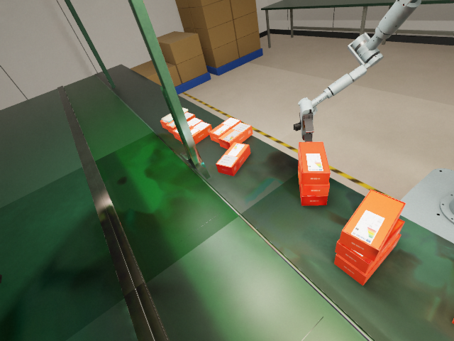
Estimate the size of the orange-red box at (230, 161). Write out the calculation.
Physical span ≈ 19.0 cm
Edges: (222, 173), (244, 144)
Apparent span = √((244 - 222)² + (173 - 144)²) = 36 px
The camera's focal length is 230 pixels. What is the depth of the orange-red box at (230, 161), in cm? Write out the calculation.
Depth = focal length × physical span / apparent span = 230 × 19.0 / 36 = 121.4 cm
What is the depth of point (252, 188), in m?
1.028
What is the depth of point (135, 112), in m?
1.945
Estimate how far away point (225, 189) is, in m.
1.058
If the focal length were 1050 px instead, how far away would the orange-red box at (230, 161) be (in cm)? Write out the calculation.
Depth = focal length × physical span / apparent span = 1050 × 19.0 / 36 = 554.2 cm
